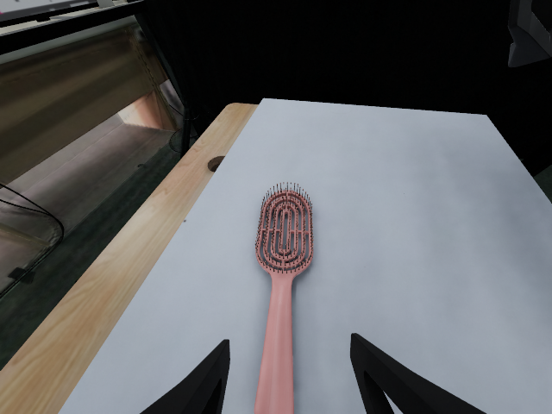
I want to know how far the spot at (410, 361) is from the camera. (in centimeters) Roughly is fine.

17

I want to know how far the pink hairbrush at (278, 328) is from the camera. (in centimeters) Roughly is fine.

17

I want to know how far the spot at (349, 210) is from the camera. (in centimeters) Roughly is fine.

27

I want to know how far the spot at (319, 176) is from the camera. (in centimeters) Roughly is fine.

32

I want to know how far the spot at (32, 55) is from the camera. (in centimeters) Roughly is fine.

83

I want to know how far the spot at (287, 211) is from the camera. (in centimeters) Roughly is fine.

26

